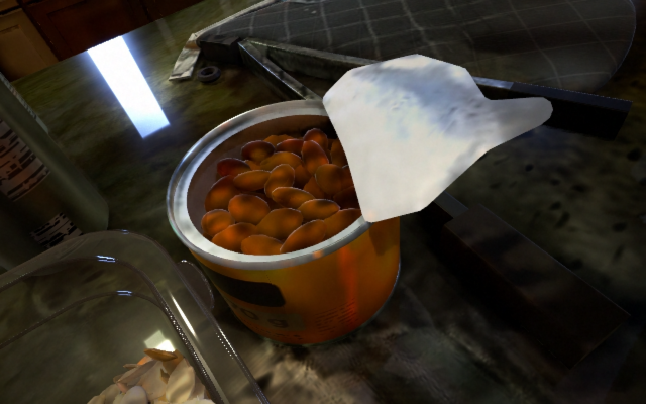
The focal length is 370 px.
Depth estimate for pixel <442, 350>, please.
13.7 cm.

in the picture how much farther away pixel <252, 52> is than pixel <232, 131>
14.1 cm.

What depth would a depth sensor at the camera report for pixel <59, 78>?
37.0 cm.

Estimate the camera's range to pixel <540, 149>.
20.0 cm.

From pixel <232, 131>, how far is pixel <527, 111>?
11.0 cm.

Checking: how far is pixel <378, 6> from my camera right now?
32.5 cm.

